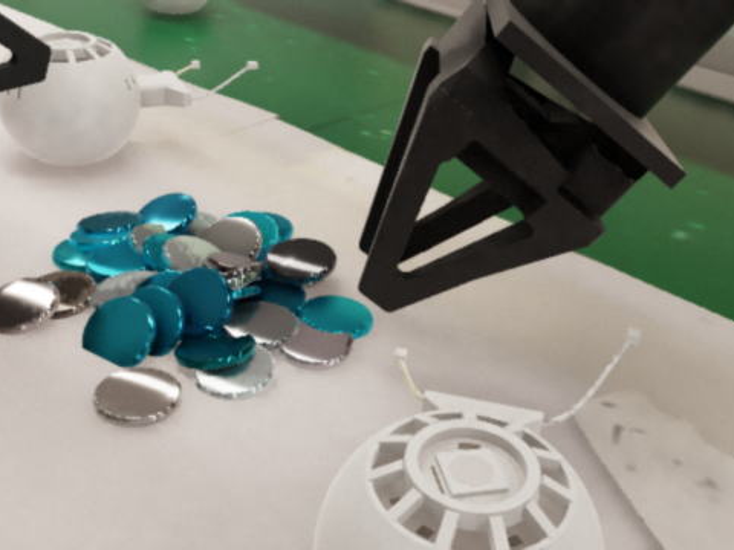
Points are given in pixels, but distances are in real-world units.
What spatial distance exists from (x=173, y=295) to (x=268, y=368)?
45mm

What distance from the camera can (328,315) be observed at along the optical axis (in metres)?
0.335

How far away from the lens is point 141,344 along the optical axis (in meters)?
0.307

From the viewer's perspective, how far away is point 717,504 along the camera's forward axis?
0.267 meters

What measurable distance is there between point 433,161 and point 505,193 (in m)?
0.026

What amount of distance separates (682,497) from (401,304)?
0.106m

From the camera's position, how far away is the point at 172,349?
31.4cm

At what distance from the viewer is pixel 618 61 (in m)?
0.261

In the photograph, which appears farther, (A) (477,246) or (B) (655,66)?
(A) (477,246)

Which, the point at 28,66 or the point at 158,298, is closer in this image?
the point at 158,298

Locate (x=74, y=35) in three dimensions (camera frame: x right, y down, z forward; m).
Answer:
(-0.136, -0.111, 0.429)

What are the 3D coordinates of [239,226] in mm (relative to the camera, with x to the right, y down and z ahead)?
(-52, -20, 377)

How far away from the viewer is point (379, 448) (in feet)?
0.669

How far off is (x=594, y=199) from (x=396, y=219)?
6.1cm

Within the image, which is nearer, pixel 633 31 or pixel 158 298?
pixel 633 31

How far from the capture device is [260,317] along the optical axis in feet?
1.073

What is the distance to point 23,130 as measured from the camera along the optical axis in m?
0.409
